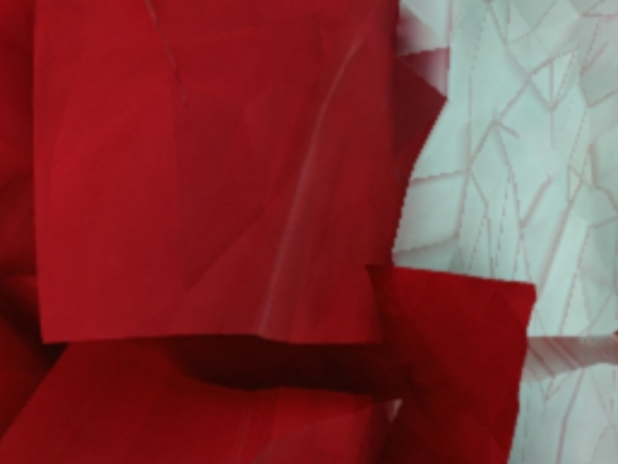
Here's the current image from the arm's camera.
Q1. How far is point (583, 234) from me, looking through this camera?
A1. Roughly 9.6 cm.

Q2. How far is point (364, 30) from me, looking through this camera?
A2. Roughly 6.4 cm.

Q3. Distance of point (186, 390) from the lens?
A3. Roughly 8.1 cm.

